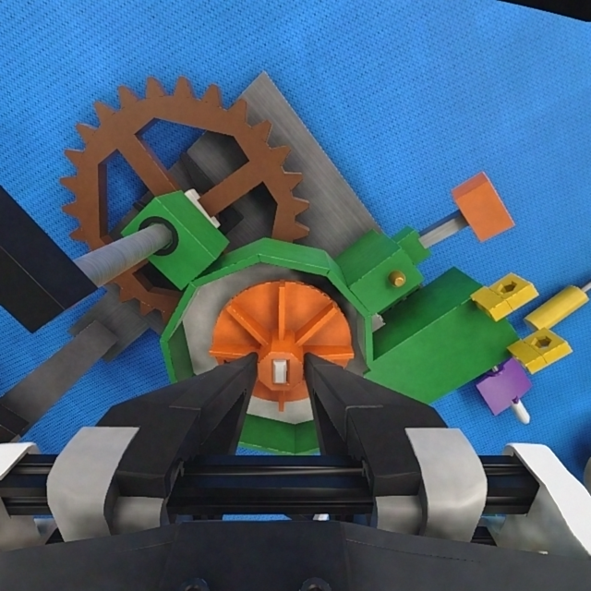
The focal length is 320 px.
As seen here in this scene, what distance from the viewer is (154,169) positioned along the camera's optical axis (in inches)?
6.64

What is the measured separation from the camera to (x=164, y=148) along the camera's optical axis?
18.9 cm

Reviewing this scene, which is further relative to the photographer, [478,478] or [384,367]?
[384,367]

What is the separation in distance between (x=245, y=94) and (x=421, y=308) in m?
0.149

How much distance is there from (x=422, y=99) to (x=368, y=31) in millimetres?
44

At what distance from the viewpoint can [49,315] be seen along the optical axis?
7.5 centimetres

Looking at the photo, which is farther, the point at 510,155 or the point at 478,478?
the point at 510,155

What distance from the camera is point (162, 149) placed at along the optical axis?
189 millimetres

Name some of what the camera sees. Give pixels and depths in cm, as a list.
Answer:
- yellow-handled pin (573, 296): 21.1 cm
- vane (495, 393): 23.9 cm
- crank (46, 296): 7.3 cm
- big gear (114, 130): 16.2 cm

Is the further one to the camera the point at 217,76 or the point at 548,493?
the point at 217,76

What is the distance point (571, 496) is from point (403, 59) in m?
0.198

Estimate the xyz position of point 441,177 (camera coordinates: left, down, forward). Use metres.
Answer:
(-0.089, -0.072, 0.195)

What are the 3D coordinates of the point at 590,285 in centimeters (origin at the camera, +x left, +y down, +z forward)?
(-19.6, -0.6, 21.2)

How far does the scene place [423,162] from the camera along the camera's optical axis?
19.2 centimetres

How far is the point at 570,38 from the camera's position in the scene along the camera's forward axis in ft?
0.550

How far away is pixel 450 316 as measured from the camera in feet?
0.516

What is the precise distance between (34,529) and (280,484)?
0.070 meters

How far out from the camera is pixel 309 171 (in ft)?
0.609
